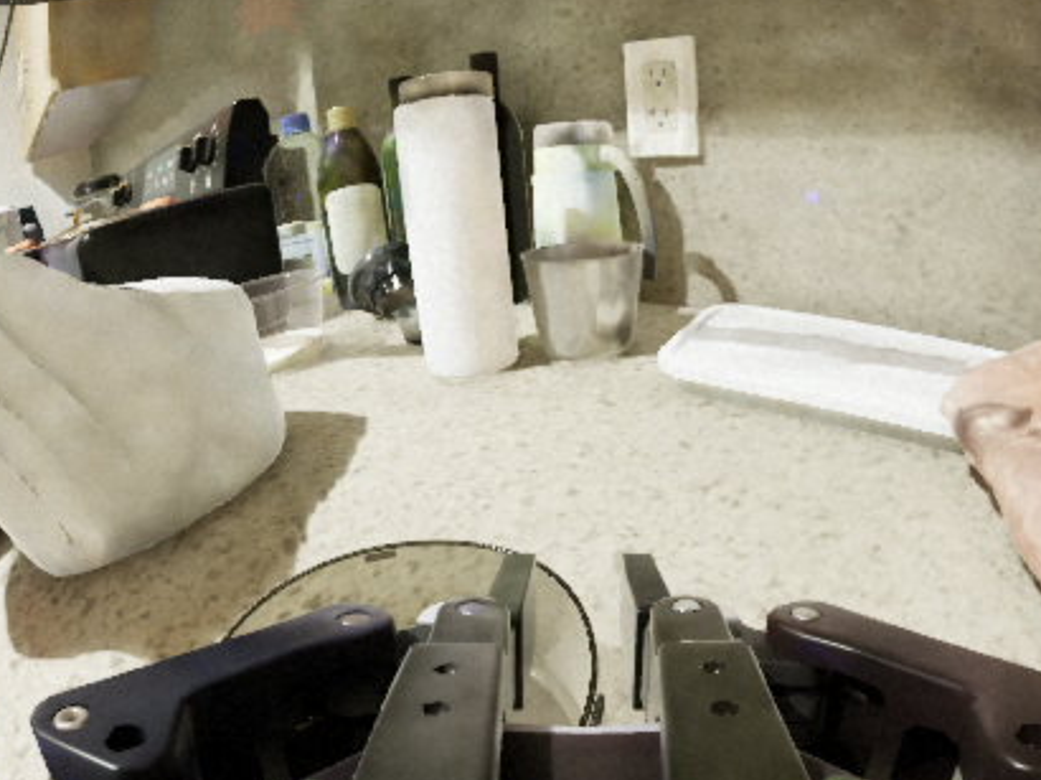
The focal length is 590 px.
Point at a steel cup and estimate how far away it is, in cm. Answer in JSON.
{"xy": [572, 329], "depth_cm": 42.0}
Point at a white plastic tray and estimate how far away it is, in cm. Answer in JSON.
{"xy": [861, 356], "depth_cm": 36.2}
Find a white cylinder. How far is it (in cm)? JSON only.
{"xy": [430, 171], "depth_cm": 35.6}
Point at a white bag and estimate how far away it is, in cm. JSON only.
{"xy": [34, 400], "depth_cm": 18.2}
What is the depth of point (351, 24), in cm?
62.4
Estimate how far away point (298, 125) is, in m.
0.67
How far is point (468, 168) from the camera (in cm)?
36.1
